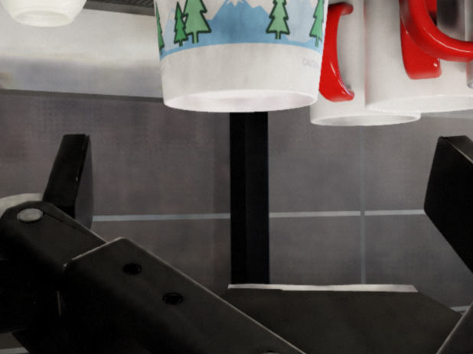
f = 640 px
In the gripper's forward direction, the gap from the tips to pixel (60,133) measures 0.32m.
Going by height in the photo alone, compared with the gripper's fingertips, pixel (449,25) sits higher.
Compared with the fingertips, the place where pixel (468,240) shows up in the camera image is lower.
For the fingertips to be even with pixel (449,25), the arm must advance 0.22m.
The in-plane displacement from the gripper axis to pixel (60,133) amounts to 0.10m left and 0.13m down.
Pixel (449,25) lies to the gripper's right.
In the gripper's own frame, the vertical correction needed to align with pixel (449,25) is 0.02m down.
